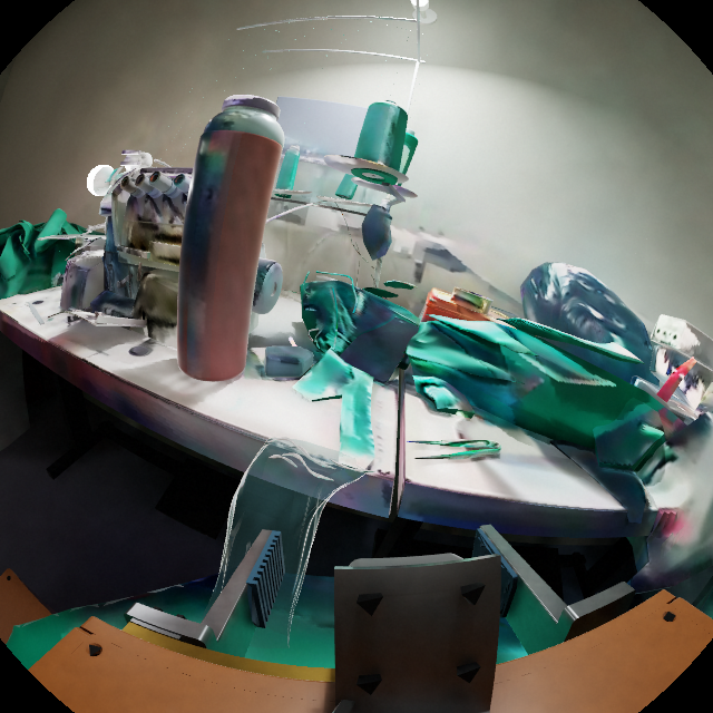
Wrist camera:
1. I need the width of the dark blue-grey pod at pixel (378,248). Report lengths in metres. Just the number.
0.059
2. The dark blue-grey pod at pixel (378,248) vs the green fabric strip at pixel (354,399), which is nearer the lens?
green fabric strip
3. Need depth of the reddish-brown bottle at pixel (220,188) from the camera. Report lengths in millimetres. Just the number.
228
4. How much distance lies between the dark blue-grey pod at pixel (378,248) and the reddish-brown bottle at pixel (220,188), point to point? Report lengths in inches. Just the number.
16.6
